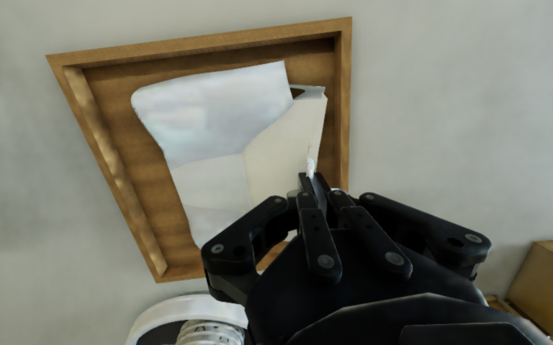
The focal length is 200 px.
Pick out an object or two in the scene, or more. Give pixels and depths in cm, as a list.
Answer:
- wooden tray [151, 52]: 14.8 cm

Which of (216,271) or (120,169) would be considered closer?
(216,271)

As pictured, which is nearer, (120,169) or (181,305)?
(120,169)

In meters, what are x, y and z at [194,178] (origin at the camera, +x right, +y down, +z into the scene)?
(-0.085, 0.006, 0.200)

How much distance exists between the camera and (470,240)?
3.36 inches

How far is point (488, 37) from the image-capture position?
0.17 meters

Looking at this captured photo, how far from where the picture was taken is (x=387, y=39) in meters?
0.17

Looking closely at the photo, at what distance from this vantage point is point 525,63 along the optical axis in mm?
185

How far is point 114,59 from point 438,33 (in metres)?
0.27

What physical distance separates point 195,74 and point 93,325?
0.40 m

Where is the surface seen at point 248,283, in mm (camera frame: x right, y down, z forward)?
(-11, 45, 79)

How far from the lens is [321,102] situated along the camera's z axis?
0.16 meters

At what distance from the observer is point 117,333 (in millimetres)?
303

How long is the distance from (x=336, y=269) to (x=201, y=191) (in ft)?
0.56

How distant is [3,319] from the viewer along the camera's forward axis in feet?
0.92

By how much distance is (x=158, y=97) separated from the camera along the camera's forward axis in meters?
0.15

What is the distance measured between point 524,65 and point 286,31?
23.0 cm

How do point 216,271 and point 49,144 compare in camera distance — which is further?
point 49,144
